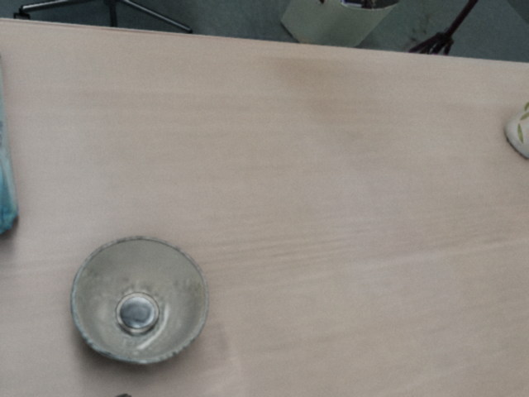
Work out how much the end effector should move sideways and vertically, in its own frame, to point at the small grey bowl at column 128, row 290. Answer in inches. Move 2.8in to the left and 1.5in down.
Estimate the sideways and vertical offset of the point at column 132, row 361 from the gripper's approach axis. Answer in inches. It's 2.2in to the left and 1.7in down.
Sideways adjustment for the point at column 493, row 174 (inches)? It's 9.9in to the right.
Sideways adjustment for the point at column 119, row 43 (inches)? It's 4.6in to the left.
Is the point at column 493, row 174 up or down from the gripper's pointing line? It's down.
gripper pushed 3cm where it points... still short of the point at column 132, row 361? yes
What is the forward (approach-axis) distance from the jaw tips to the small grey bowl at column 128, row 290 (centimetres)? About 11.4cm.
